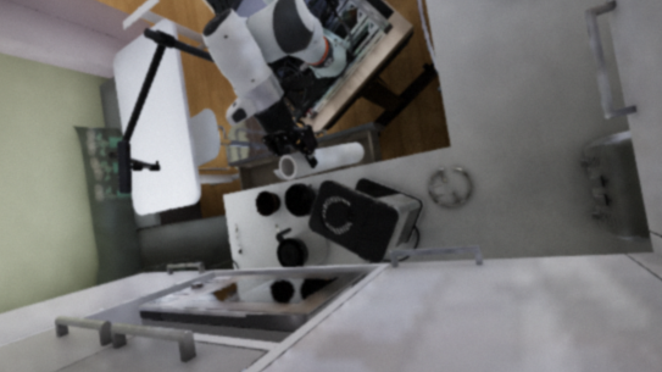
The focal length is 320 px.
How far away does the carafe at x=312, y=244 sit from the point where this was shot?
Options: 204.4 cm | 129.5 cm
129.5 cm
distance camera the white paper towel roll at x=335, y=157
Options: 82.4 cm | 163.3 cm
82.4 cm
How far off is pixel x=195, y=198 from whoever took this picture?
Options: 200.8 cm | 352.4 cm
200.8 cm
